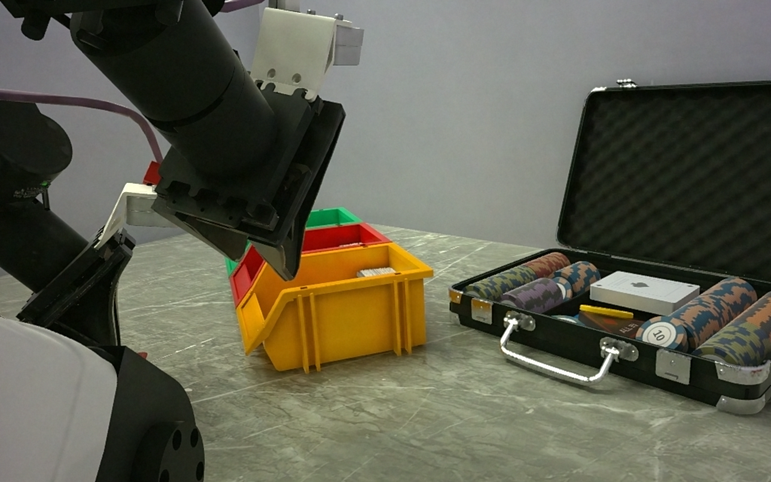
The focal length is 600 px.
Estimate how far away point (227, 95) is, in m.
0.296
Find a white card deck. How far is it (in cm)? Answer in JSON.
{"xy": [618, 289], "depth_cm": 62.3}
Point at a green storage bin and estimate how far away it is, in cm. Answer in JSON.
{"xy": [327, 216], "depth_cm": 88.6}
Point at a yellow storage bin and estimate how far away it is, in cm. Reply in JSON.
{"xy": [394, 313], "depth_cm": 56.4}
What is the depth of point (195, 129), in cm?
29.8
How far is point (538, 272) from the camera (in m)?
0.676
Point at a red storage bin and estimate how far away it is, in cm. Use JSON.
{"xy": [353, 236], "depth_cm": 77.7}
